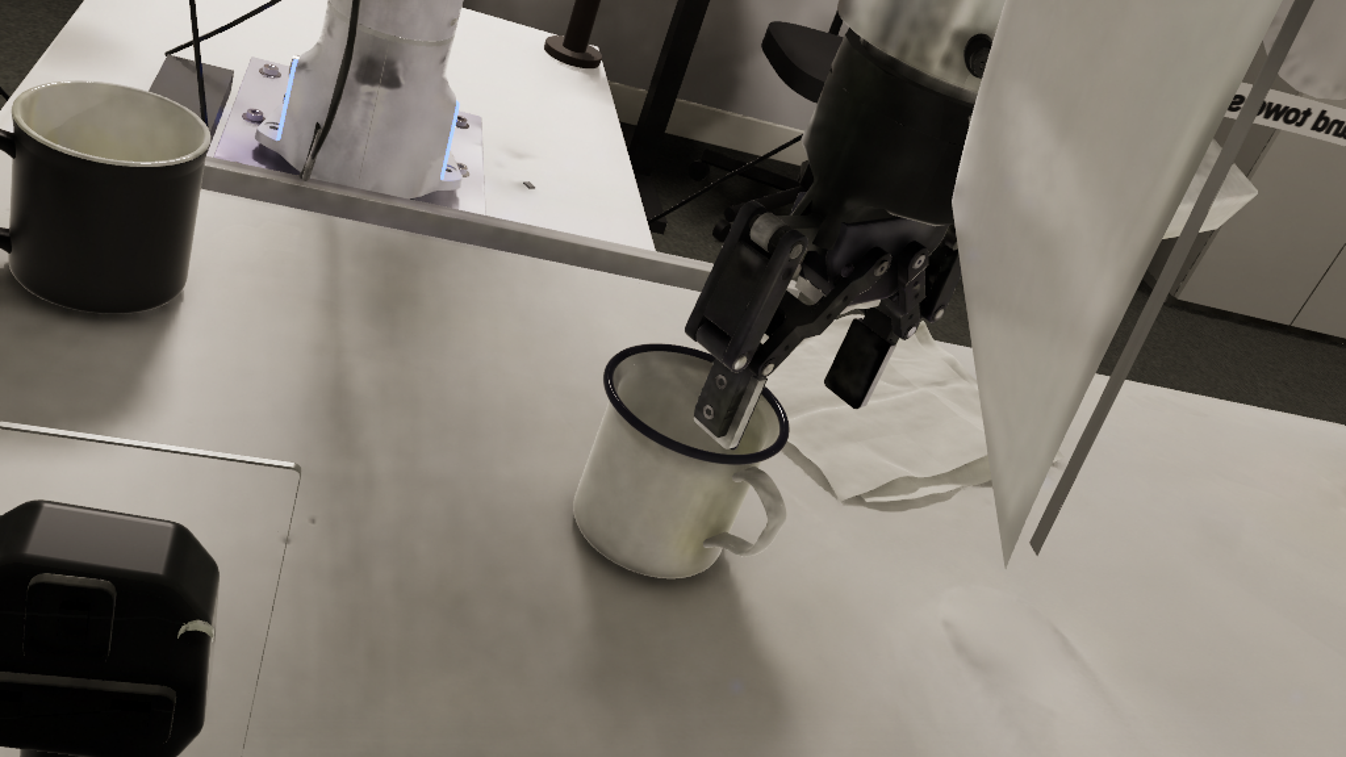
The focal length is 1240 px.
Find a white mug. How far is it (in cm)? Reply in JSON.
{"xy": [674, 511], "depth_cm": 57.9}
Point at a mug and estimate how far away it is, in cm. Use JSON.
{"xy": [122, 229], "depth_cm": 61.0}
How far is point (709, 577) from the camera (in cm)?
61.9
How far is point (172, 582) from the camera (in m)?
0.219
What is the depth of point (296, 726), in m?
0.468
